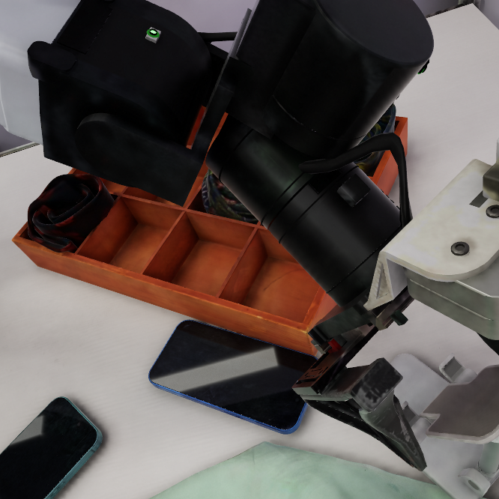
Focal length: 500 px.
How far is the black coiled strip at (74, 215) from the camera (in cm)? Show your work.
True size ≈ 6.6 cm
Edge pixels: (44, 189), (91, 230)
Size in the image = sqrt((91 - 44)^2 + (230 - 189)^2) = 62 px
Distance = focal length * true size / size in the image = 500 * 6.6 / 62 = 53.2 cm
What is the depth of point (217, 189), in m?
0.490
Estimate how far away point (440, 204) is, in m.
0.179
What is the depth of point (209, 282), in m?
0.505
